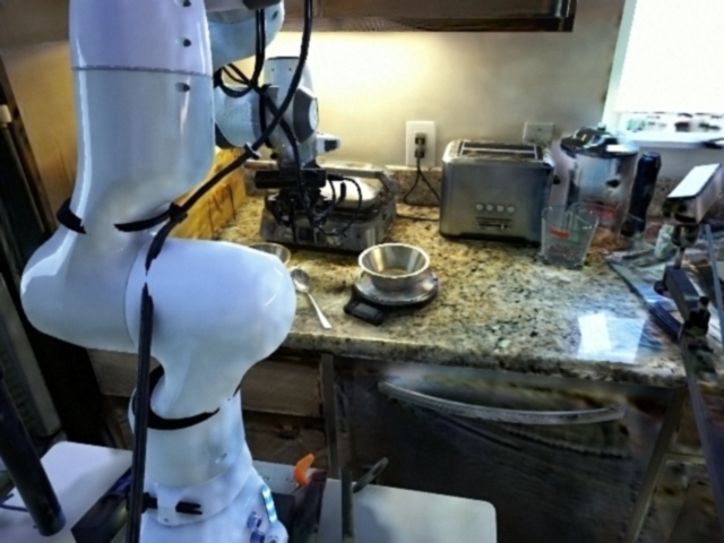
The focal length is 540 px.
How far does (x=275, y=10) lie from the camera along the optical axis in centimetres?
65.2

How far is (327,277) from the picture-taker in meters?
1.171

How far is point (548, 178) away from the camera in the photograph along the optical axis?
47.08 inches

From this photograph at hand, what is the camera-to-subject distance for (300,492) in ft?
2.443

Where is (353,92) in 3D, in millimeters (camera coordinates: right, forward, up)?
(-22, 1402, 462)

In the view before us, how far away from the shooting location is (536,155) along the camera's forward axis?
4.036 feet

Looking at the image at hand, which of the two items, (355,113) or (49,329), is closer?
(49,329)

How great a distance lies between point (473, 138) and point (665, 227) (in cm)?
50.0

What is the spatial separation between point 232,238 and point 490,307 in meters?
0.658

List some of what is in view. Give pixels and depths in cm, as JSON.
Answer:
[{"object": "pepper mill", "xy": [636, 209], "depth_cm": 121.1}, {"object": "silver bowl", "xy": [408, 263], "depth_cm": 111.1}, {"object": "silver spoon", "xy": [303, 277], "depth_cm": 115.0}, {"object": "silver toaster", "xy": [519, 173], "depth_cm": 119.9}, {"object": "glass measuring cup", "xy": [569, 247], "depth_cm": 115.5}]

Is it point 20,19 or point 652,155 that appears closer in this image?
point 20,19

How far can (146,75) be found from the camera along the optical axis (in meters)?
0.410

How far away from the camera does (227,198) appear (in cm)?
139.5

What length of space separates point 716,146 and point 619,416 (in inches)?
29.63

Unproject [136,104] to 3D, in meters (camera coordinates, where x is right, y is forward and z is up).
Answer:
(-0.171, 0.413, 0.127)

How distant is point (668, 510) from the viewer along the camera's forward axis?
41.59 inches

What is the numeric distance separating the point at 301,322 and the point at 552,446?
0.529 metres

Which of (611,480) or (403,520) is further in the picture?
(611,480)
